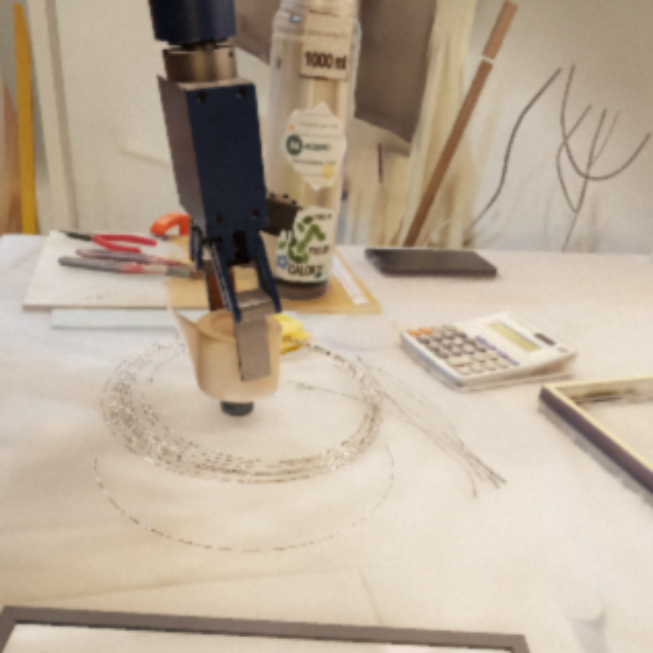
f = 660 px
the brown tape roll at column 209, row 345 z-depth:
0.475 m
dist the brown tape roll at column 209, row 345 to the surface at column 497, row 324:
0.350 m
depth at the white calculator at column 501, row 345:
0.663 m
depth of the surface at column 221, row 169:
0.409 m
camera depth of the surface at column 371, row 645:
0.306 m
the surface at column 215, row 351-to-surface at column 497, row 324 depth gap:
0.230 m
